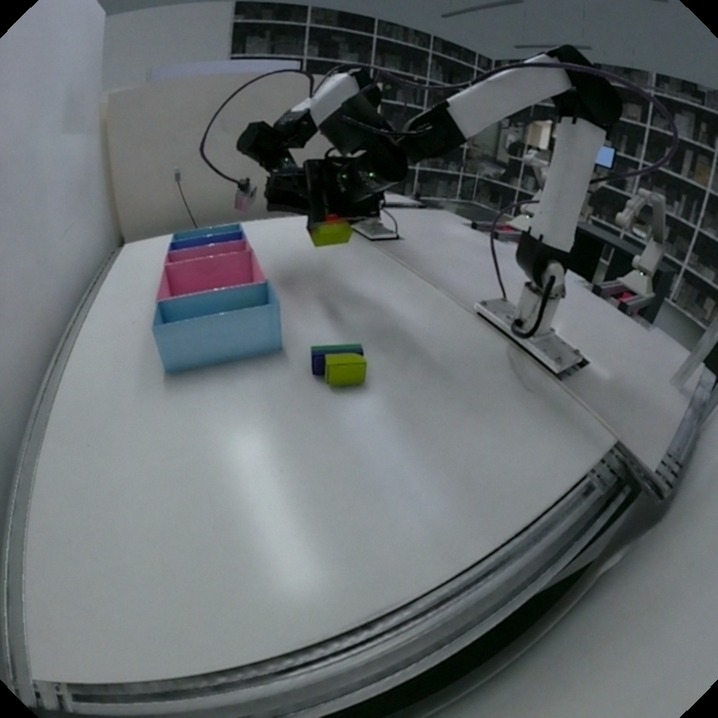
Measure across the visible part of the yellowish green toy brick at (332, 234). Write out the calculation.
True span: about 7.1 cm
Edges: (311, 237), (353, 232)
Span in the image = sqrt((353 - 311)^2 + (237 - 232)^2) = 42 px
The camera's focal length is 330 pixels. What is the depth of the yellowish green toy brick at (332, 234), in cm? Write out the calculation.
Distance = focal length * true span / span in the image = 330 * 7.1 / 42 = 55.8 cm
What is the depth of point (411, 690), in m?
0.56
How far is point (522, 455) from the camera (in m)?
0.33
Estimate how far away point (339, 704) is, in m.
0.16
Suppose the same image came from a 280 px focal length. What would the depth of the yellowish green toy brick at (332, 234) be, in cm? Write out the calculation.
Distance = focal length * true span / span in the image = 280 * 7.1 / 42 = 47.3 cm
